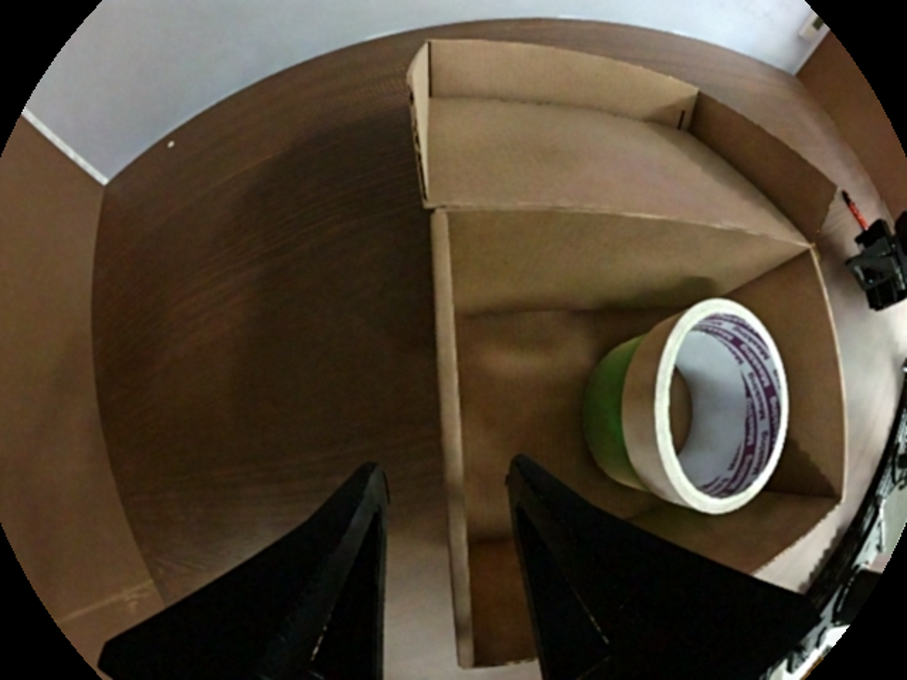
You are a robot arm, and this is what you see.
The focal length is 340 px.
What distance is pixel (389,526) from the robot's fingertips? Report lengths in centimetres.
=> 10.1 cm
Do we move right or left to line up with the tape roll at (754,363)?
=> right
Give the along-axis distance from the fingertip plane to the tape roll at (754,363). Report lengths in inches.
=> 1.1 in
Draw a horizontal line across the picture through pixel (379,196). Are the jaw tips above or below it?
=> below
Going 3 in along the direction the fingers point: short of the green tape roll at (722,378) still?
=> nope
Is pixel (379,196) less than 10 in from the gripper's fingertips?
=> yep
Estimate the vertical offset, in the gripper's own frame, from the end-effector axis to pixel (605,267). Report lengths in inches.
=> 1.9 in up
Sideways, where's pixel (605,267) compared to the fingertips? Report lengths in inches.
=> 2.8 in right
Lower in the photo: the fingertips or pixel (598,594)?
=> pixel (598,594)
